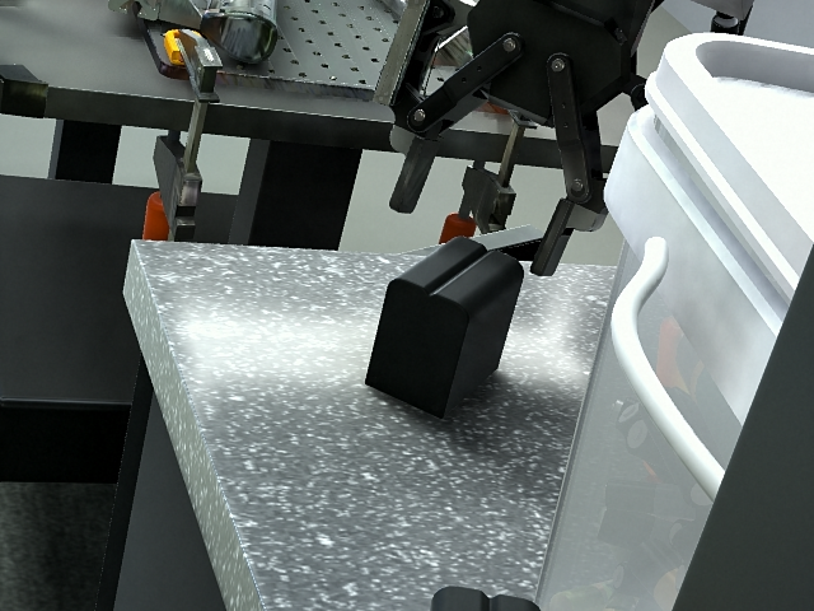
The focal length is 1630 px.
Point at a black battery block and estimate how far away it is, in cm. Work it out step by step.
Location: (420, 368)
Edge pixels: (419, 409), (468, 238)
Span in the image = sqrt((468 - 419)^2 + (409 - 238)^2) = 178 px
Actual span: about 8.8 cm
Depth = focal length * actual span / span in the image = 1630 * 8.8 / 178 = 80.6 cm
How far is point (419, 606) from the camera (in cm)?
63.9
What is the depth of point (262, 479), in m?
0.690
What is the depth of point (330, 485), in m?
0.697
